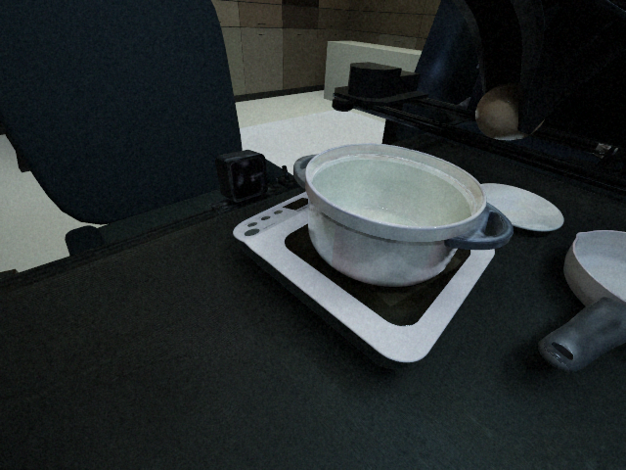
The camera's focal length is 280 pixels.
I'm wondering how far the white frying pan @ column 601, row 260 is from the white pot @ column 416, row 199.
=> 192 millimeters
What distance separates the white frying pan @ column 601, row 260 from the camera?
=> 263 millimeters
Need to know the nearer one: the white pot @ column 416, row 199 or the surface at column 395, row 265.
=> the surface at column 395, row 265
